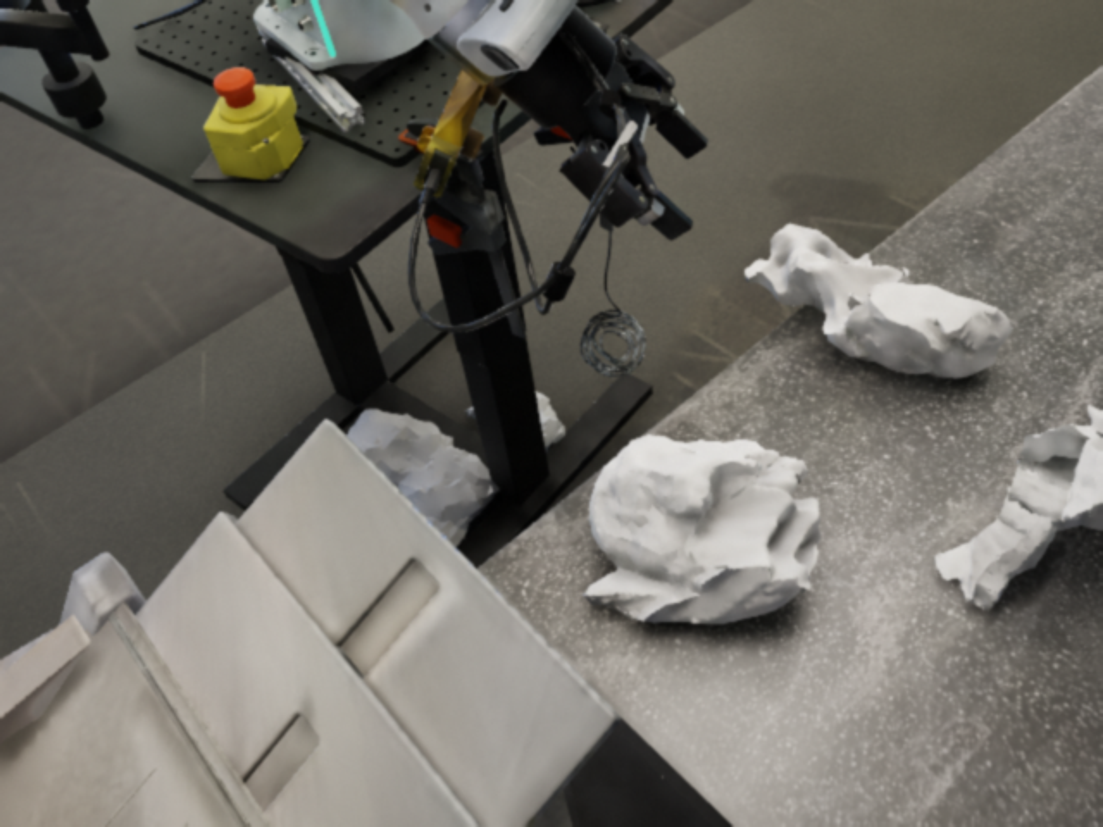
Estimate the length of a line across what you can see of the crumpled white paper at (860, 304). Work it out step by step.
True span ~ 18.9 cm
Edge pixels: (757, 260), (994, 362)
Apparent span = sqrt((994 - 757)**2 + (362 - 260)**2) = 258 px
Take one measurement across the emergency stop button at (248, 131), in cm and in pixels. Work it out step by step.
True span ~ 10.3 cm
Edge pixels: (207, 121), (306, 145)
Apparent span = sqrt((306 - 207)**2 + (145 - 121)**2) = 102 px
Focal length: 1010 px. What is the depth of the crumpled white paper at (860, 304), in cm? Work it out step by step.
Distance = focal length * true span / apparent span = 1010 * 18.9 / 258 = 74.0 cm
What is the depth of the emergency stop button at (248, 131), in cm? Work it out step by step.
Distance = focal length * true span / apparent span = 1010 * 10.3 / 102 = 102.0 cm
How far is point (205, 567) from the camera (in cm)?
67.9
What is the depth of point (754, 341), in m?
1.940
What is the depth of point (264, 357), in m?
2.033
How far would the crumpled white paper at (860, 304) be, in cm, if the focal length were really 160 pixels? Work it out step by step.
Distance = focal length * true span / apparent span = 160 * 18.9 / 258 = 11.7 cm
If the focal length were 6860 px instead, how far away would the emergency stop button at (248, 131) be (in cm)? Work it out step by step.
Distance = focal length * true span / apparent span = 6860 * 10.3 / 102 = 692.7 cm
